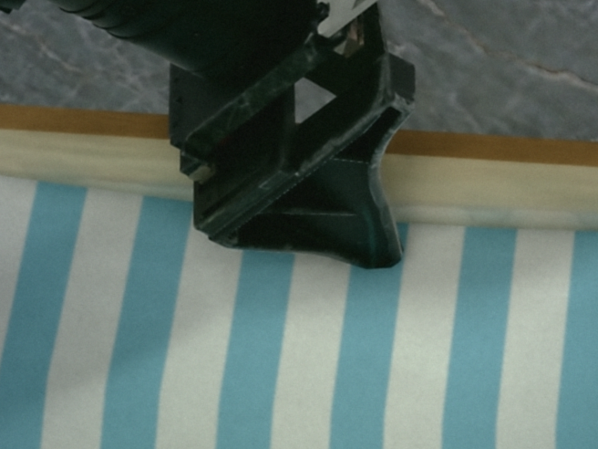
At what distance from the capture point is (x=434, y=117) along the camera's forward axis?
4.519ft

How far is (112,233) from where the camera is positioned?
1226mm

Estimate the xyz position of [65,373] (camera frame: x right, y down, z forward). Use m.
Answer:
(-0.082, 0.052, 1.194)

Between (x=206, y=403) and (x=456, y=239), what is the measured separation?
11.3 centimetres

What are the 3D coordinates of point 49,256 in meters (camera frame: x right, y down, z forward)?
(-0.089, 0.012, 1.218)

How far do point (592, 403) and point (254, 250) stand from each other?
0.430 feet

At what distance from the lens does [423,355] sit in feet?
3.957

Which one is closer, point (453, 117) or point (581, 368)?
point (581, 368)

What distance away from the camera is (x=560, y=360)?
3.952 feet

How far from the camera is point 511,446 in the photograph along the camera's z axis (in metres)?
1.187

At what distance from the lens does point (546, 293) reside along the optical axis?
3.991ft

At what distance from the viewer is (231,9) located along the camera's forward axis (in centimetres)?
113.3

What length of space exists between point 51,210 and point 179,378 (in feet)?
0.269

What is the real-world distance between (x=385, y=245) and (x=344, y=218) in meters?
0.023

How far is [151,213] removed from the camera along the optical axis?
1232 millimetres

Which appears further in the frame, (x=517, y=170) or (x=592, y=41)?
(x=592, y=41)

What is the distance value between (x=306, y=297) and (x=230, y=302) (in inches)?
1.08

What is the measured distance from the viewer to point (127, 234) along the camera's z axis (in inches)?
48.26

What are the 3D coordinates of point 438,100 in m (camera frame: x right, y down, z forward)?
(0.057, -0.050, 1.382)

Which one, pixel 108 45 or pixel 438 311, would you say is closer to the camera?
pixel 438 311

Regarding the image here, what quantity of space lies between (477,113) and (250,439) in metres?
0.244
